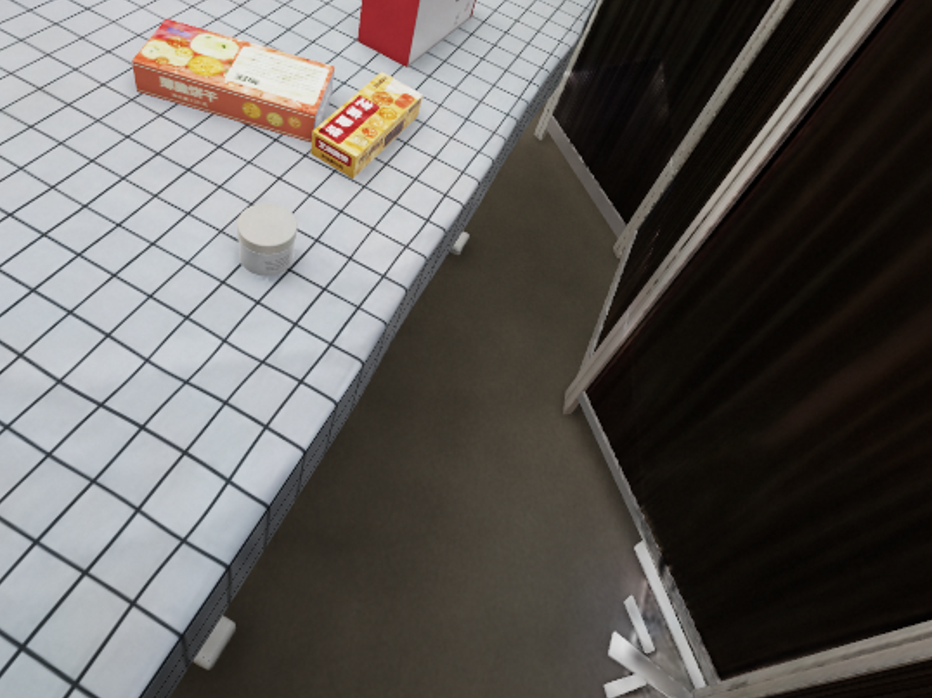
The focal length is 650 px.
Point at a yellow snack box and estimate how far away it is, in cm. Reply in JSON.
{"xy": [375, 101], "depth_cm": 76.2}
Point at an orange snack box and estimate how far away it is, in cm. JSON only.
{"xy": [231, 94], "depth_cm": 70.7}
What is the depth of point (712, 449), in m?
1.046
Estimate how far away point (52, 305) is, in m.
0.542
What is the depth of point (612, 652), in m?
1.151
